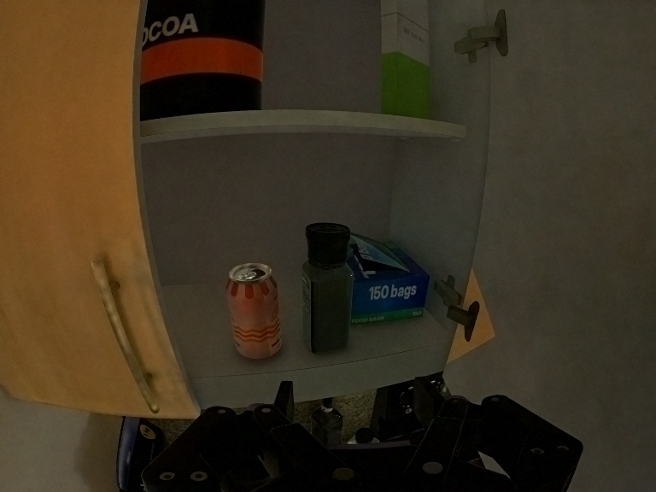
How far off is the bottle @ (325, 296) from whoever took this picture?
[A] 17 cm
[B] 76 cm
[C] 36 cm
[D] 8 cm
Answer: [C]
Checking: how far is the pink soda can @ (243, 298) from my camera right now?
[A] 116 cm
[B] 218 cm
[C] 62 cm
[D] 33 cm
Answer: [D]
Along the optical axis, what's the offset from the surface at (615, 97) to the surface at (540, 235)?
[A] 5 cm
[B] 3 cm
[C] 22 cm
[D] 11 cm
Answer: [D]
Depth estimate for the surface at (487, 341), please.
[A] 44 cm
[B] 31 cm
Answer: [B]
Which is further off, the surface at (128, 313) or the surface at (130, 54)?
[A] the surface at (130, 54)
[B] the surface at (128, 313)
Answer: [B]
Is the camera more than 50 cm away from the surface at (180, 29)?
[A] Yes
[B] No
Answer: [B]
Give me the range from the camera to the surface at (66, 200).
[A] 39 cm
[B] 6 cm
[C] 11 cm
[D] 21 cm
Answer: [D]
